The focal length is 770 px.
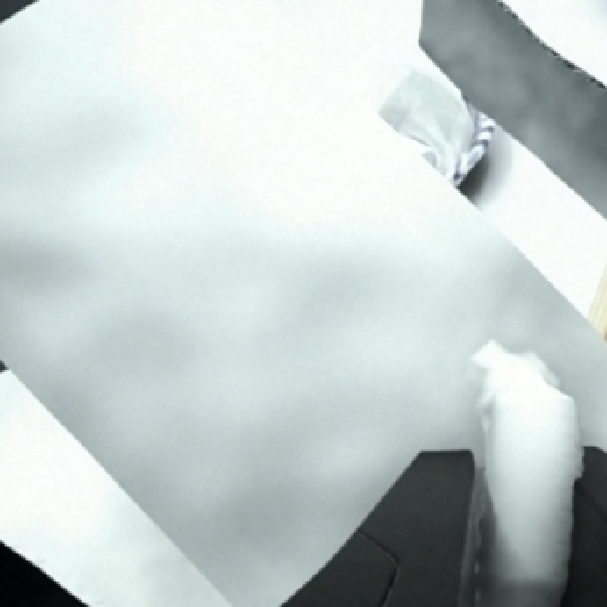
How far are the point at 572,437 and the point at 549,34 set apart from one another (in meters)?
0.679

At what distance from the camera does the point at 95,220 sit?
101mm

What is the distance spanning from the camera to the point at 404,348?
95mm

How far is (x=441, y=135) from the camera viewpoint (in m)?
0.618

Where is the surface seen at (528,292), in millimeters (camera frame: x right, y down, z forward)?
(28, -1, 93)

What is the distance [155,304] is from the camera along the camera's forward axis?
3.96 inches

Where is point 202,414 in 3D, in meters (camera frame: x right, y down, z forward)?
(-0.013, 0.014, 0.102)

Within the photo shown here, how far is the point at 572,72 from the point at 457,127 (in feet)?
1.534

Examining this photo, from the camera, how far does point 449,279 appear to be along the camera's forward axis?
9.2 centimetres

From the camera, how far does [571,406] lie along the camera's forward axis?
0.276 feet

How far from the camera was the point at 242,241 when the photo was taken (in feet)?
0.321

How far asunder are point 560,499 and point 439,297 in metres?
0.027

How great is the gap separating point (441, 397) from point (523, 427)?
0.013 metres

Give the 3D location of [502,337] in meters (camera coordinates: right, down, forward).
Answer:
(0.025, 0.004, 0.093)

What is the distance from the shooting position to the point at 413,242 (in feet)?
0.305

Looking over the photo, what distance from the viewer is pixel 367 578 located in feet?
0.215
